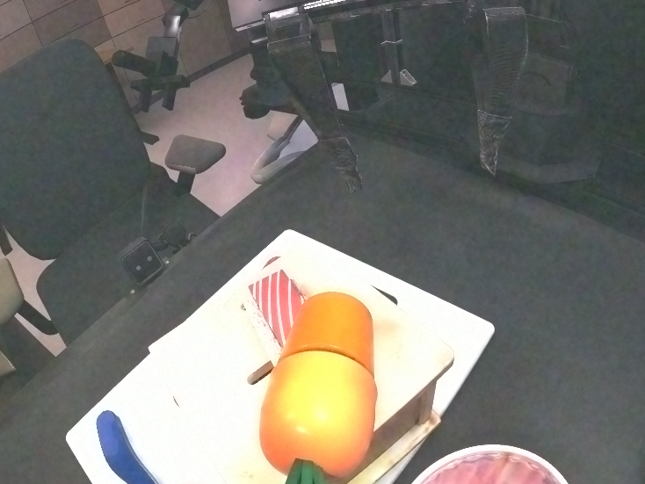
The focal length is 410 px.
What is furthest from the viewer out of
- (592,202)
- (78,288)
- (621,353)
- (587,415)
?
(78,288)

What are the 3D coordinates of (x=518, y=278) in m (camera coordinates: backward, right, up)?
(-0.395, 0.208, -0.036)

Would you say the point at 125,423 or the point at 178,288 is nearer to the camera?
the point at 125,423

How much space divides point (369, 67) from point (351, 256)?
1.937 ft

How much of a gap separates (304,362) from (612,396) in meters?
0.318

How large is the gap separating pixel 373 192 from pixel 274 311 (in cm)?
34.4

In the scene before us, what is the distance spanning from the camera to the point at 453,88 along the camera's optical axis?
2.355ft

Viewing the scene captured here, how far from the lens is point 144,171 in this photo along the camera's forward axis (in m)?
1.033

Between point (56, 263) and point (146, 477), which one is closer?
point (146, 477)

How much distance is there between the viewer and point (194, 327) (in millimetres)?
273

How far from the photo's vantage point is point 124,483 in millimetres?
291

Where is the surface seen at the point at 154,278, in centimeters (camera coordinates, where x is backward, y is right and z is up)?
(-49.5, -21.8, -4.5)

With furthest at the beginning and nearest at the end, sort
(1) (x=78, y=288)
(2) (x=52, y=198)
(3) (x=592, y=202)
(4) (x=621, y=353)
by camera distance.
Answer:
1. (2) (x=52, y=198)
2. (1) (x=78, y=288)
3. (3) (x=592, y=202)
4. (4) (x=621, y=353)

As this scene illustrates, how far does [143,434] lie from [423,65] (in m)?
0.753

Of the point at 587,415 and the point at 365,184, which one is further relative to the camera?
the point at 365,184

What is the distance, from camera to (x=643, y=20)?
0.410 m

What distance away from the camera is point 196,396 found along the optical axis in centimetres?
23.2

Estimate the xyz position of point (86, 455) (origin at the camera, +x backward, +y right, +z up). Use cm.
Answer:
(-31.4, -23.3, -20.7)

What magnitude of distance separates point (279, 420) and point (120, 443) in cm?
28.9

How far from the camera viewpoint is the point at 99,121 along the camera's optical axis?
900 millimetres

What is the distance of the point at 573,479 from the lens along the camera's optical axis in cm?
23.9

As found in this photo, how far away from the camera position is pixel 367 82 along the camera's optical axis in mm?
815

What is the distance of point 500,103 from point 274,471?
8.49 inches
